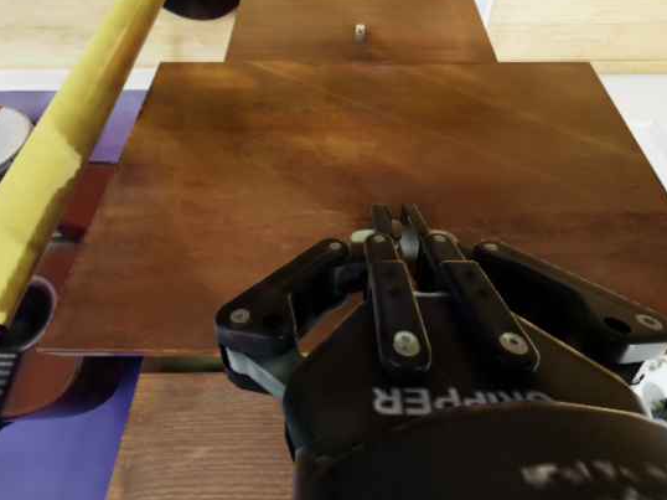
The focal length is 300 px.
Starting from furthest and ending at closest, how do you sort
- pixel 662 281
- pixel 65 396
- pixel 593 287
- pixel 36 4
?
1. pixel 36 4
2. pixel 65 396
3. pixel 662 281
4. pixel 593 287

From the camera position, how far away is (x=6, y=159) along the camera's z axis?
732 mm

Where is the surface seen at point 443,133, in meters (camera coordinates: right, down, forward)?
(0.076, -0.081, 0.208)

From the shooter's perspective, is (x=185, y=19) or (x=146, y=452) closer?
(x=146, y=452)

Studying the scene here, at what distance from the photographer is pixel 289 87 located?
22.9 cm

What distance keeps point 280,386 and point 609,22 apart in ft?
4.431

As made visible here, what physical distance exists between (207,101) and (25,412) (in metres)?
0.525

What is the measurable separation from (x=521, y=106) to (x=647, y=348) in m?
0.199

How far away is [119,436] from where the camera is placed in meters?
0.565

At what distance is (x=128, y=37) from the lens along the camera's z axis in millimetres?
502

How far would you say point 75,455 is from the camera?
553 millimetres

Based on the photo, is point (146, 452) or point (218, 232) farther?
point (146, 452)

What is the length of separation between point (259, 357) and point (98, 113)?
0.530 m

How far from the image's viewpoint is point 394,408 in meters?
0.066

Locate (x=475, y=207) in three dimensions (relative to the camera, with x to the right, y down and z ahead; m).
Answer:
(0.085, -0.026, 0.182)

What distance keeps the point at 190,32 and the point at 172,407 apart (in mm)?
1081

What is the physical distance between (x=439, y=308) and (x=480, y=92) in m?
0.206

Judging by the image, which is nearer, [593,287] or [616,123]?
[593,287]

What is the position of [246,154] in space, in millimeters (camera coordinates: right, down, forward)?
(-58, -64, 200)

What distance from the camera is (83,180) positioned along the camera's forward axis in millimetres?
607

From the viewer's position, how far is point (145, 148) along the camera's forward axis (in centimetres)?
20.2

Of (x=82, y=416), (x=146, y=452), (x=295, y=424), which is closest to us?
(x=295, y=424)

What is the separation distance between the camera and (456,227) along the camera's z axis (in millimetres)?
176
